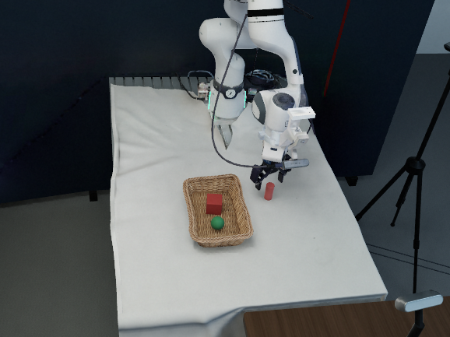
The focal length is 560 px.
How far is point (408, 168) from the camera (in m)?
2.337
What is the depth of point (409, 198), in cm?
312.2
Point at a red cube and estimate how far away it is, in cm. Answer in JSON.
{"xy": [214, 198], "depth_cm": 181.4}
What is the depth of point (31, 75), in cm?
233.6
